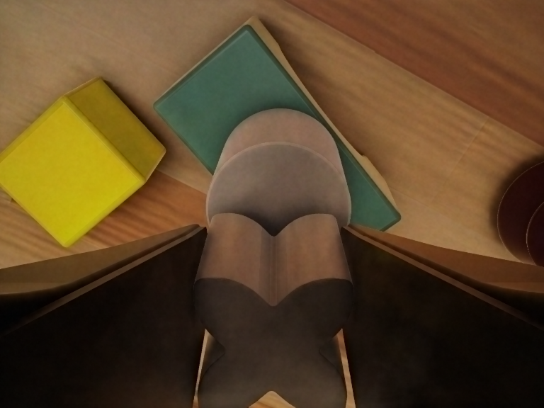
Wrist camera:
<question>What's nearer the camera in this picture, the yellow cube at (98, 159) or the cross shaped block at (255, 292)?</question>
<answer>The cross shaped block.</answer>
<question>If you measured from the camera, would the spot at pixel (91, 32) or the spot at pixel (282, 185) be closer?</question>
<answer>The spot at pixel (282, 185).</answer>
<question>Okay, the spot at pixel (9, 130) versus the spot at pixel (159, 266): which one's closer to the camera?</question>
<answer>The spot at pixel (159, 266).</answer>
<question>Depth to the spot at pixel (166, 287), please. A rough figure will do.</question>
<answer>Approx. 3 inches.</answer>
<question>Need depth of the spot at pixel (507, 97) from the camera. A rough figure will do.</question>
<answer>Approx. 7 inches.</answer>
